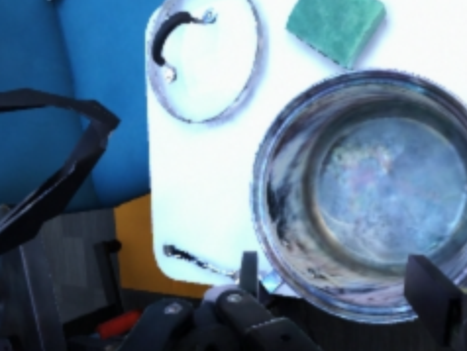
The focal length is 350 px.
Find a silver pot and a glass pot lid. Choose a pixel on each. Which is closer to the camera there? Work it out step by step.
Silver pot: pixel (383, 183), depth ≈ 32.8 cm
Glass pot lid: pixel (197, 87), depth ≈ 40.3 cm
Comparison: 32.8 < 40.3
Closer: silver pot
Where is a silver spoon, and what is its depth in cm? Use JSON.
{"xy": [177, 251], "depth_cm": 46.6}
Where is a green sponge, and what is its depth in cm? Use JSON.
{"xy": [318, 24], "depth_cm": 33.5}
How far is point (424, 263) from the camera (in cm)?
14.8
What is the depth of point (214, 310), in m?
0.114
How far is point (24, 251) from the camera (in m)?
0.401
